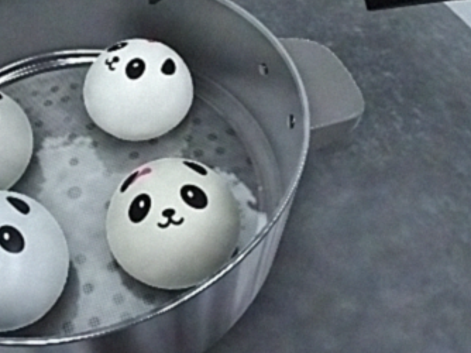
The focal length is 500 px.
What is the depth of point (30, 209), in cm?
20.2
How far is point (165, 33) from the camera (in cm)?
31.2
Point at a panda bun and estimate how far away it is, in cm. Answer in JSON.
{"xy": [179, 204], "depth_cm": 22.0}
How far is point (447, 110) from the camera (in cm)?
39.3
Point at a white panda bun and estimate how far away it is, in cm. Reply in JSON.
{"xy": [130, 99], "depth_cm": 26.5}
